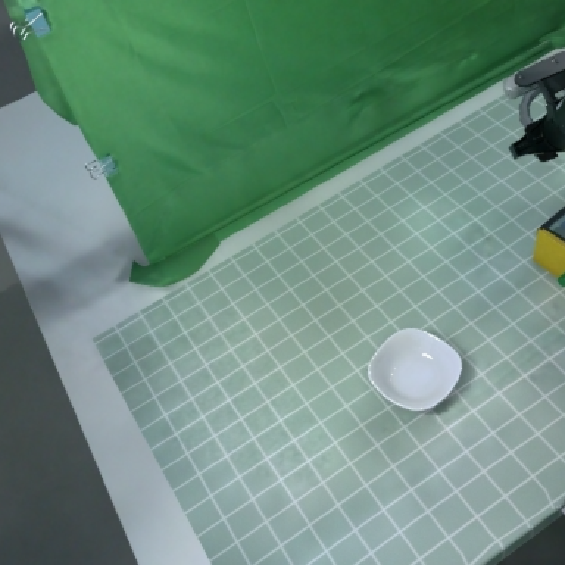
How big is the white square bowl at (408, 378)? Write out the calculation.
Actual size ≈ 12.7 cm
Edge pixels: (379, 346), (449, 393)
Size in pixels = √((449 - 379)² + (393 - 346)²) = 84 px
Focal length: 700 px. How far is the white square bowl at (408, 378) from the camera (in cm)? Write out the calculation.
Distance from the camera = focal length × actual size / size in pixels = 700 × 12.7 / 84 = 105.8 cm
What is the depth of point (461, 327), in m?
1.101
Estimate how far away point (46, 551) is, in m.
1.790
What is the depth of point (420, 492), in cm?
96.2
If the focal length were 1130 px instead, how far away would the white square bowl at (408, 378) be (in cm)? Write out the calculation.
Distance from the camera = focal length × actual size / size in pixels = 1130 × 12.7 / 84 = 170.8 cm
